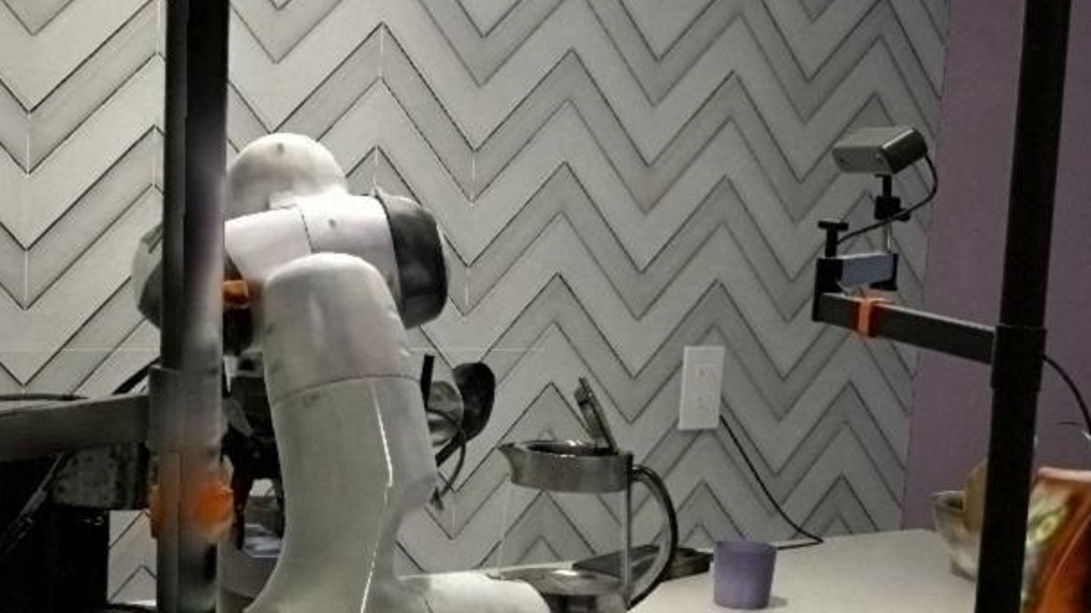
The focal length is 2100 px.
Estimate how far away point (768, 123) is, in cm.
306.3
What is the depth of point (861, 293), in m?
3.272
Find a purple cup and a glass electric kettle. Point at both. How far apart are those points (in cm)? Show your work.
Purple cup: pixel (741, 579), depth ≈ 270.5 cm
Glass electric kettle: pixel (549, 497), depth ≈ 229.6 cm
Difference across the image ≈ 22.0 cm
Depth difference = 270.5 − 229.6 = 40.9 cm
Distance = √(difference across the image² + depth difference²) = √(22.0² + 40.9²) = 46.4 cm
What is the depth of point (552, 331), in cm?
284.6
